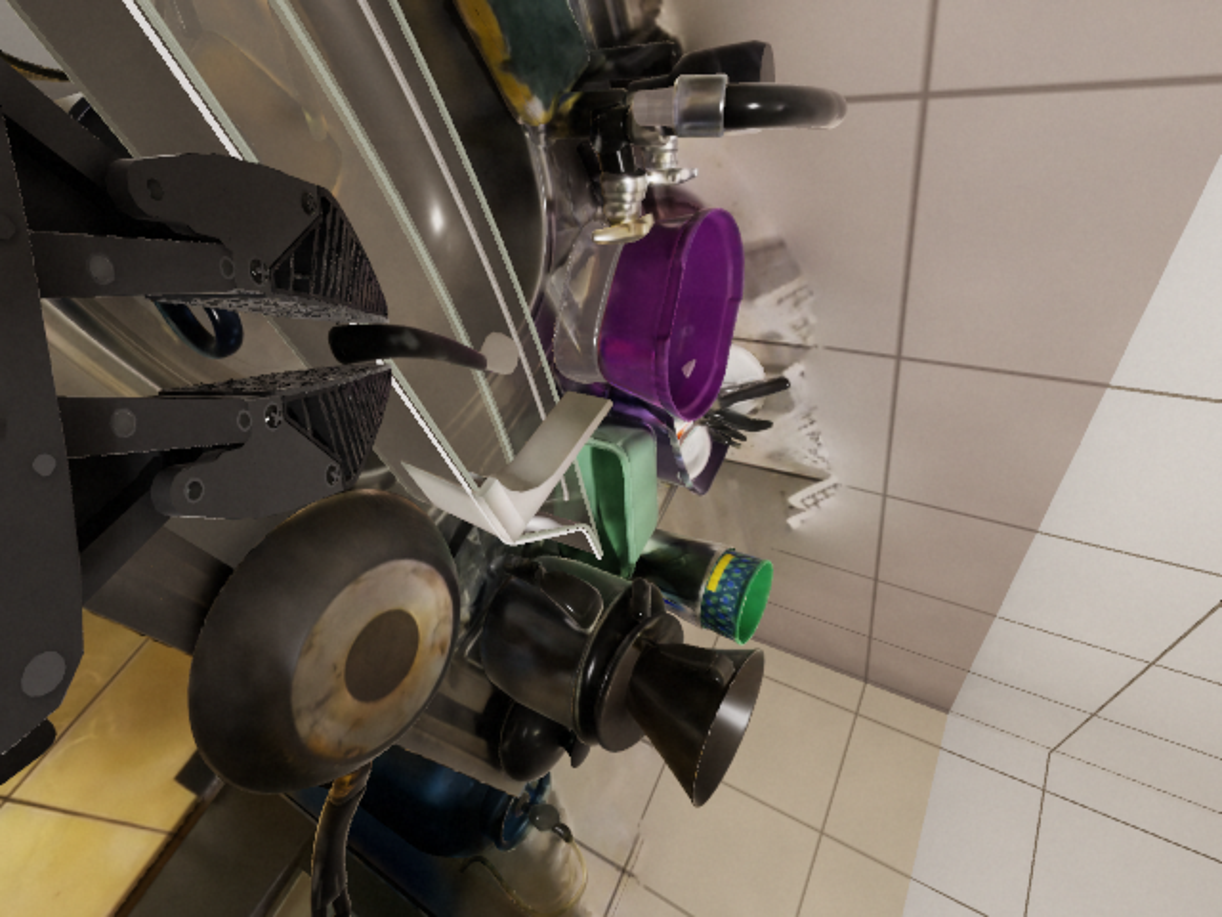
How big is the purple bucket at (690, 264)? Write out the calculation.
True size ≈ 16.1 cm
Edges: (650, 402), (693, 214)
Apparent size = √((693 − 650)² + (402 − 214)²) = 193 px
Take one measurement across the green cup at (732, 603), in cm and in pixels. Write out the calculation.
True size ≈ 8.9 cm
Edges: (722, 635), (749, 554)
Apparent size = √((749 − 722)² + (635 − 554)²) = 85 px
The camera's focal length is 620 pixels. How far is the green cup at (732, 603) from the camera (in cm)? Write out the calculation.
Depth = focal length × true size / apparent size = 620 × 8.9 / 85 = 64.9 cm
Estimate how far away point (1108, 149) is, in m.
0.427
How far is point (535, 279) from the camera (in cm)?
55.0
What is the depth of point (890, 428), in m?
0.750
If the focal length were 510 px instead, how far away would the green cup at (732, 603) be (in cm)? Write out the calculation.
Depth = focal length × true size / apparent size = 510 × 8.9 / 85 = 53.4 cm
